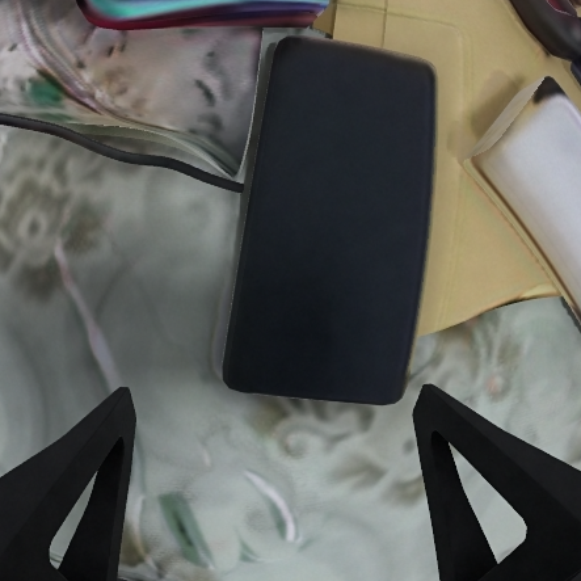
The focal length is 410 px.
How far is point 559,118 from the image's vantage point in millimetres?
155

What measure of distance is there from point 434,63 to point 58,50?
178mm

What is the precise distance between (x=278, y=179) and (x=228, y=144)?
0.082 feet

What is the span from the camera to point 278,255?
0.167 meters

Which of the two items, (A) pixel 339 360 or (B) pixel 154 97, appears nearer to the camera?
(B) pixel 154 97

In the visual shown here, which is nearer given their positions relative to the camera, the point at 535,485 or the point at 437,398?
the point at 535,485

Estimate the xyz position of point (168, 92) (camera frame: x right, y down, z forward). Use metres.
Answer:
(-0.046, -0.080, 0.143)

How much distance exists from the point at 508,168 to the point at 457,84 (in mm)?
60

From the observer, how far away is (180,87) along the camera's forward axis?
14.4 centimetres

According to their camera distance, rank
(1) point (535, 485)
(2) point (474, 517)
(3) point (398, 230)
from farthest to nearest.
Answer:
(3) point (398, 230), (2) point (474, 517), (1) point (535, 485)

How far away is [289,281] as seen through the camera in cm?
16.8

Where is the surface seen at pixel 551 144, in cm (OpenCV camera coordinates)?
(12.3, -6.9, 15.5)

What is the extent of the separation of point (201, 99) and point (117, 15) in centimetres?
4.9

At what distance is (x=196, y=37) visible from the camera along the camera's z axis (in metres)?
0.144

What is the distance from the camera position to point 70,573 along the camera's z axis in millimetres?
74

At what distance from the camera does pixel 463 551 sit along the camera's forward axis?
0.089 meters

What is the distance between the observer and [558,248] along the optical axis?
166 millimetres
